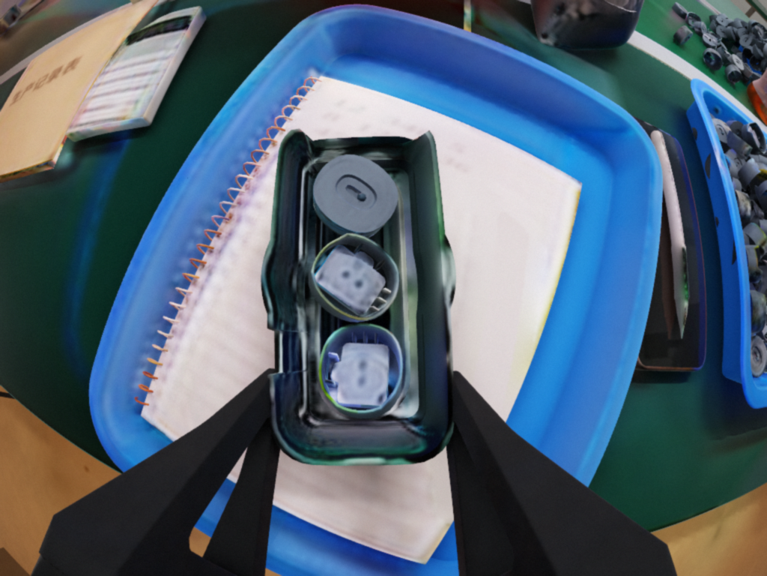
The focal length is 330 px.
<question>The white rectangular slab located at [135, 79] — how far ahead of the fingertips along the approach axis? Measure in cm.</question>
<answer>Approx. 14.7 cm</answer>
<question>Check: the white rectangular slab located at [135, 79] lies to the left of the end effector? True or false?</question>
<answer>True</answer>
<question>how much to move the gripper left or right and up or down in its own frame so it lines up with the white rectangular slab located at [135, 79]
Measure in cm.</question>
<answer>Left: 17.4 cm; up: 12.3 cm</answer>
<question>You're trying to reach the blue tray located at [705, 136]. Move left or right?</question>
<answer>Right</answer>
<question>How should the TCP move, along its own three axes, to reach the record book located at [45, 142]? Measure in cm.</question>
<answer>Left: 27.5 cm; up: 10.0 cm; forward: 12.4 cm</answer>
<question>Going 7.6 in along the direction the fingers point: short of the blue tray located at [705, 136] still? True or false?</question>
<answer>False</answer>
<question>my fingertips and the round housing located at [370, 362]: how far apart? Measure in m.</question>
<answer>Approx. 0.008 m</answer>
